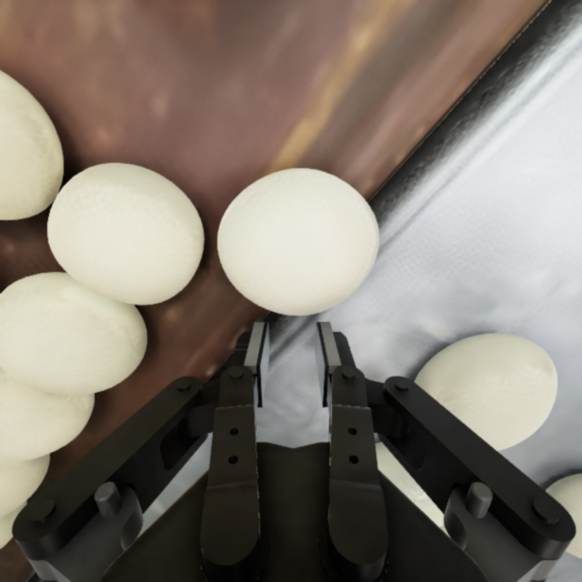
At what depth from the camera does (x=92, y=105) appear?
12.8 centimetres

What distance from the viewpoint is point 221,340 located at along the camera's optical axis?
0.584 ft

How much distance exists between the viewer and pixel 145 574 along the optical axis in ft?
0.218

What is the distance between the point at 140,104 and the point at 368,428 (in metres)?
0.145

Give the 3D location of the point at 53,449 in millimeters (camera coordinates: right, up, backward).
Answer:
(-123, -82, -167)

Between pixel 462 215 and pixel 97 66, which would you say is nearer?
pixel 97 66

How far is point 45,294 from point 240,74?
11.6cm

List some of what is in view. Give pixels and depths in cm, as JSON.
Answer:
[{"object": "cream dough ball", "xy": [274, 255], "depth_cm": 11.7}]

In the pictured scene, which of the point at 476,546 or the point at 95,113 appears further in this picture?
the point at 95,113

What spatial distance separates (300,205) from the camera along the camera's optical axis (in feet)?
0.379

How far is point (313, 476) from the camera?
8.5 cm

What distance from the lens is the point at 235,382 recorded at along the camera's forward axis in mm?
117

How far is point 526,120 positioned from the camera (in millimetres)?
128

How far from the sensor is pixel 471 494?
0.082m

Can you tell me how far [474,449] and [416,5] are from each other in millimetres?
150

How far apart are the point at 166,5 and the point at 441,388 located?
0.625 ft

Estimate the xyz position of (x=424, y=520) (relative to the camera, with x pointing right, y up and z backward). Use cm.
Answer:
(3.2, -5.4, -7.6)
